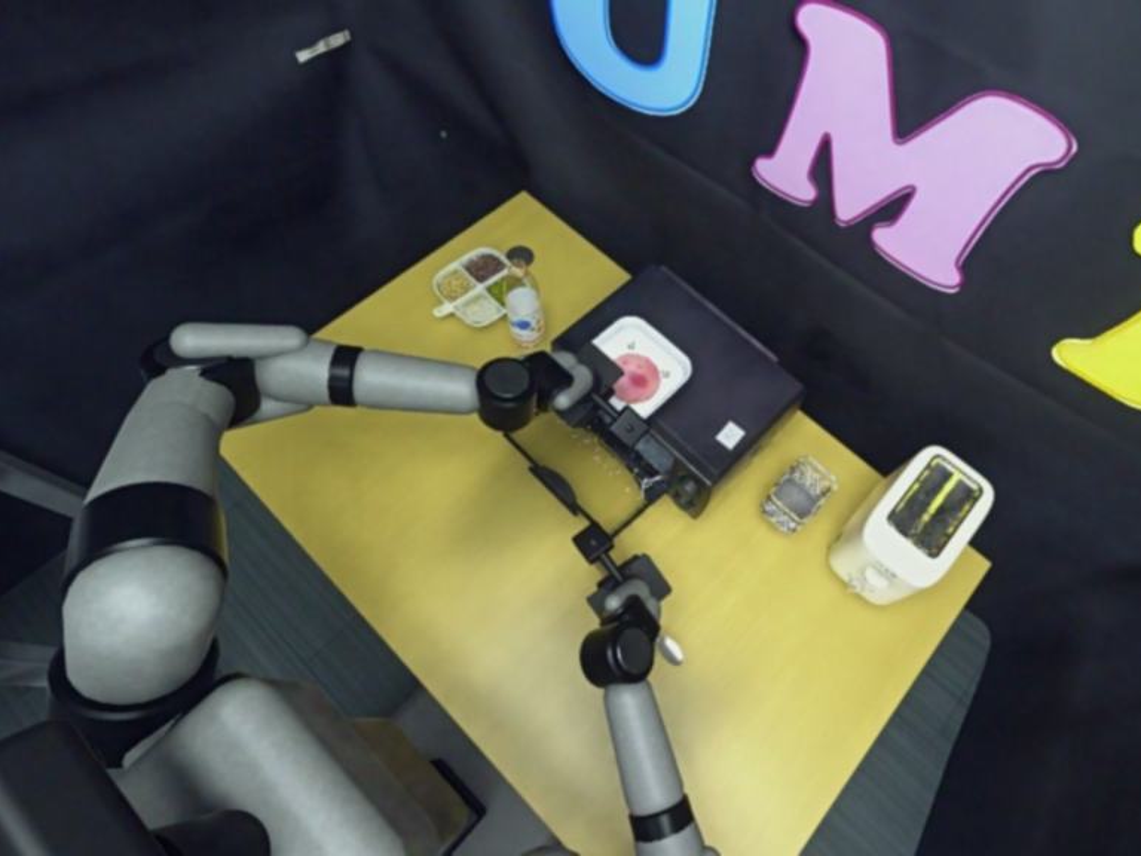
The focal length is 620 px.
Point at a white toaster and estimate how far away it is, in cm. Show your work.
Pixel: (920, 553)
Opposite edges: (860, 593), (964, 463)
Size in the image = √((964 - 860)² + (593 - 463)²) = 166 px
Real size ≈ 26.2 cm
Distance = focal length × real size / size in the image = 620 × 26.2 / 166 = 97.9 cm
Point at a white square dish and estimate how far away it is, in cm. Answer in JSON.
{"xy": [660, 352], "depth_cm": 96.0}
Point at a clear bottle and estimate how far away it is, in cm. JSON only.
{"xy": [523, 332], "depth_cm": 112.6}
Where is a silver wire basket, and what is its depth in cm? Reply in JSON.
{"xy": [792, 504], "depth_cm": 109.3}
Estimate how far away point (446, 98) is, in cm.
134.6
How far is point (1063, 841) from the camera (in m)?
1.121
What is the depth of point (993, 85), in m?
0.681
